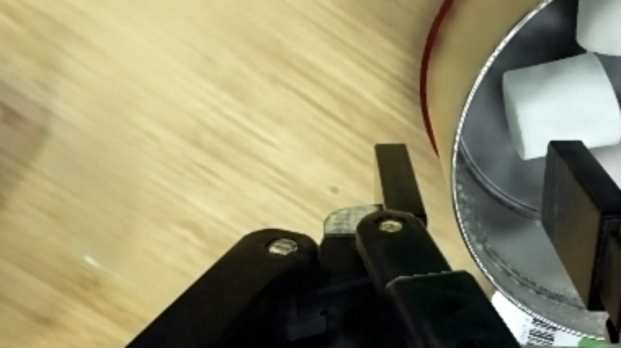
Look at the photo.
[request] How far off is the spot at pixel column 308, row 121 from whoever took this picture? I need it in centimeters.
[reply] 28.6
[request] distance camera the spot at pixel column 175, row 327
I need it in centimeters.
[reply] 10.3
[request] Guess how far the spot at pixel column 455, row 23 is from the lens. I need it in centimeters.
[reply] 23.3
[request] Distance between the spot at pixel column 40, row 201 and the spot at pixel column 308, row 121 please
I need it in centimeters.
[reply] 11.5
[request] Depth estimate for the spot at pixel column 40, row 201, please. I need it in centimeters.
[reply] 30.5
[request] Give an estimate of the distance between the spot at pixel column 455, row 23 and the spot at pixel column 178, row 249. I need it in centimeters.
[reply] 14.9
[request] depth from camera for the spot at pixel column 178, row 249
I need it in centimeters.
[reply] 31.1
